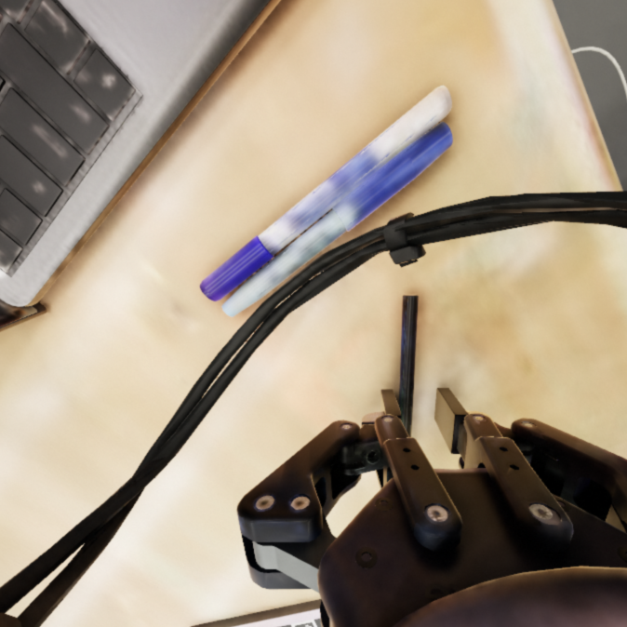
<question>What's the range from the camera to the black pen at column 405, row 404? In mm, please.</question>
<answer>roughly 145 millimetres</answer>
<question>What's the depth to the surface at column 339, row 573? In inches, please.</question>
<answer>roughly 1.9 inches</answer>
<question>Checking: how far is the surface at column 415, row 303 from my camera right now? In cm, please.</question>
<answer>roughly 14.1 centimetres</answer>
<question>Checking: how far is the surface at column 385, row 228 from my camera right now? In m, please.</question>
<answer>roughly 0.088 metres</answer>
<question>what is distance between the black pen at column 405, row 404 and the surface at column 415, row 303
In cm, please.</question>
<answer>roughly 5.7 centimetres</answer>
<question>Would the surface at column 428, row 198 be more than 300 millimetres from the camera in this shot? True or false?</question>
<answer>false</answer>
